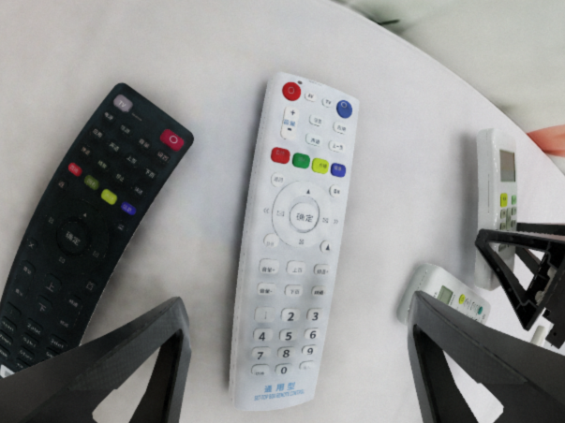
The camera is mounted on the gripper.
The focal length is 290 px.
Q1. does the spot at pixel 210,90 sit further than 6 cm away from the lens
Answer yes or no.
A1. Yes.

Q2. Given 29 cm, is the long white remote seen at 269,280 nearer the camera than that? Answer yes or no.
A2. Yes.

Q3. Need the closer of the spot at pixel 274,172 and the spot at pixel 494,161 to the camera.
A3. The spot at pixel 274,172.

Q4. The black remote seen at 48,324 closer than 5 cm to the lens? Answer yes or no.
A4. No.

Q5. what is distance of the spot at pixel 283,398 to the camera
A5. 14.0 cm.

